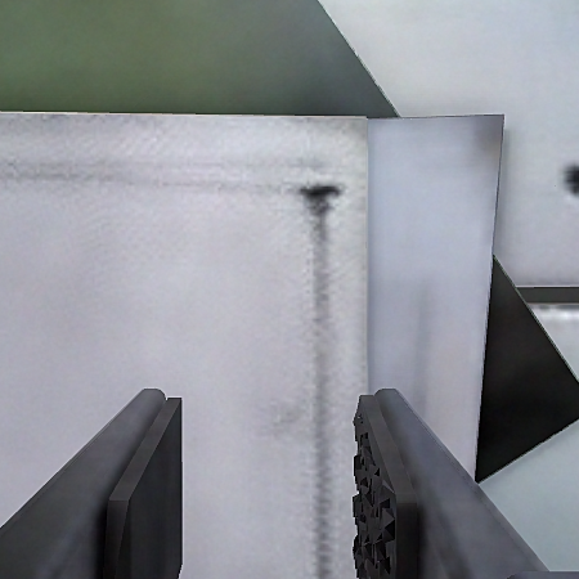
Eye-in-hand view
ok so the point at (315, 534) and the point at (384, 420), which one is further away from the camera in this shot Looks like the point at (315, 534).
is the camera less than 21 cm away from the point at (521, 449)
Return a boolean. True
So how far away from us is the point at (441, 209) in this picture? It's 16.4 cm away.
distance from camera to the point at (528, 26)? I'd say 16.4 cm.
